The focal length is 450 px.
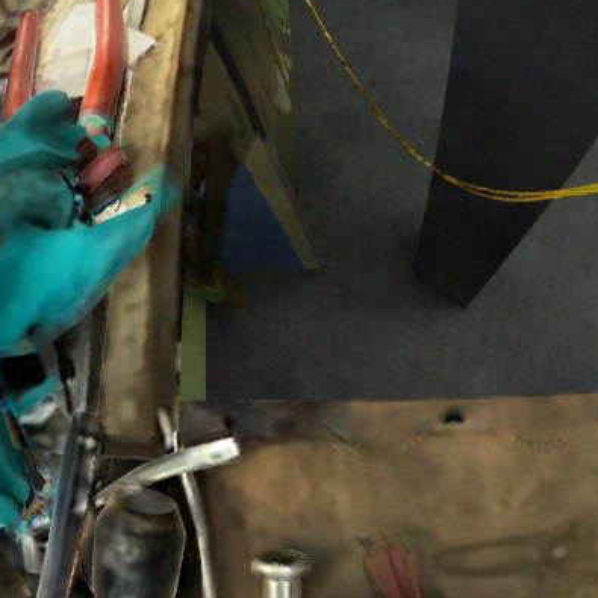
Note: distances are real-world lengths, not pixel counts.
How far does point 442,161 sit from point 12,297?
0.49 meters

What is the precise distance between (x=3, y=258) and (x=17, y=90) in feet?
0.31

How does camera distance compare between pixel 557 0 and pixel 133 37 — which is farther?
pixel 557 0

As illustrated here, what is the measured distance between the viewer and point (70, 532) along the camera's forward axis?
113mm

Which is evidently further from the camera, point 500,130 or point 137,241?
point 500,130

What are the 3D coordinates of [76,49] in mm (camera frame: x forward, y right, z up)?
(171, -102, 121)

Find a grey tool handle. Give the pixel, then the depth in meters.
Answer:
(79, 482), 0.117 meters

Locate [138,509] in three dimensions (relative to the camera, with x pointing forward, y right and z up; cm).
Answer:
(11.3, -4.6, -6.0)

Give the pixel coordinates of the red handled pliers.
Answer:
(111, 71)

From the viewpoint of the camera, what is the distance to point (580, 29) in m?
0.22

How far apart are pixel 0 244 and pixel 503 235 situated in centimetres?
54.5

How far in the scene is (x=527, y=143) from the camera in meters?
0.36

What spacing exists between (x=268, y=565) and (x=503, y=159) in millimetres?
424

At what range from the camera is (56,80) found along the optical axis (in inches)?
6.59

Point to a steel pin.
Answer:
[286, 595]

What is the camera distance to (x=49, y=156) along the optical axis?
12.9cm

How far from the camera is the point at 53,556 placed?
110mm

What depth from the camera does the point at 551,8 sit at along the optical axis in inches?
8.67

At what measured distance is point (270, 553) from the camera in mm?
128

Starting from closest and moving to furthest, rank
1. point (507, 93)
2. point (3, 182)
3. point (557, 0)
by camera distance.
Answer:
1. point (3, 182)
2. point (557, 0)
3. point (507, 93)
